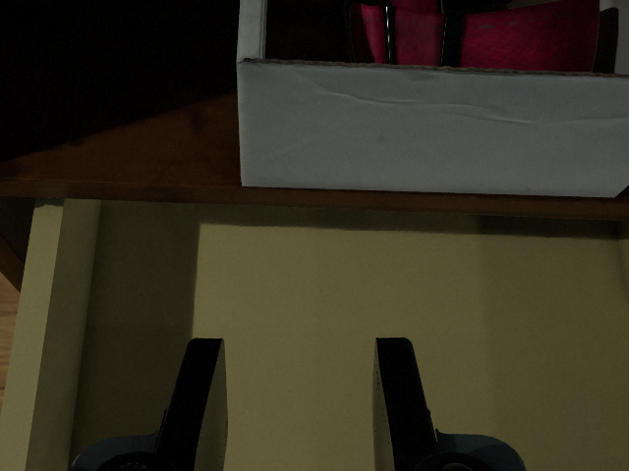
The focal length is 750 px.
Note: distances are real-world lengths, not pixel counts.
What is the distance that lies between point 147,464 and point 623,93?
18.0 cm

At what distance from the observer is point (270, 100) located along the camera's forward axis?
0.223 metres

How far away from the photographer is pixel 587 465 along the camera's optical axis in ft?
1.184

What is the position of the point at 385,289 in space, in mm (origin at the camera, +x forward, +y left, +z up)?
(386, -37, -28)

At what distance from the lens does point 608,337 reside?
0.386m

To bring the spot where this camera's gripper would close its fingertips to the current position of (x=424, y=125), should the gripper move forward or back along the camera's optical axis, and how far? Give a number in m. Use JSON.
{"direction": "forward", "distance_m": 0.093}

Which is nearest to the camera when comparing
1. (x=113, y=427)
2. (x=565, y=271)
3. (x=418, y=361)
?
(x=113, y=427)

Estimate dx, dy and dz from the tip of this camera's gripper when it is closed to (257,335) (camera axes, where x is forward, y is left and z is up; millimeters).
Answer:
(228, 26, -21)

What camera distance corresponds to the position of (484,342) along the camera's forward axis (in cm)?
38.0

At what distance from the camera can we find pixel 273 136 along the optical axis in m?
0.245

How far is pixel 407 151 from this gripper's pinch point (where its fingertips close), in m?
0.129

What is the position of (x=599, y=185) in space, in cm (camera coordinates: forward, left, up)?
(28.1, -10.6, 1.9)

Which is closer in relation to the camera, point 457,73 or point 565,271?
point 457,73

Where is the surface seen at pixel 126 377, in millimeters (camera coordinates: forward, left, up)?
(360, 90, -68)

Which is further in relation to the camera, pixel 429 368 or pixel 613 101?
pixel 429 368

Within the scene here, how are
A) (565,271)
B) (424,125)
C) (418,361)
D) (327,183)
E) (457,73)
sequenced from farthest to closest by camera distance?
(565,271) > (418,361) > (327,183) > (424,125) > (457,73)

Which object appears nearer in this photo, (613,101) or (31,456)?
(613,101)

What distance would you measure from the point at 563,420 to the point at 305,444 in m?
0.127

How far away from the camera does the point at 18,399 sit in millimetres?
288

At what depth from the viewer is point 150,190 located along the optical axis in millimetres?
284

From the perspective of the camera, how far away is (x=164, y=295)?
0.376m

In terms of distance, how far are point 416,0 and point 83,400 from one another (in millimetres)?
234

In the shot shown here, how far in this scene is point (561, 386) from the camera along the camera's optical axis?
0.374 m

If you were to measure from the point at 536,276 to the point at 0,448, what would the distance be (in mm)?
267

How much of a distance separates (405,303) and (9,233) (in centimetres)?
19.2

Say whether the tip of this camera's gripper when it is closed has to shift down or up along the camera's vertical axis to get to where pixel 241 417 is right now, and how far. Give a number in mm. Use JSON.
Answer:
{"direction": "down", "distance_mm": 58}

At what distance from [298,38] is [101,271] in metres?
0.159
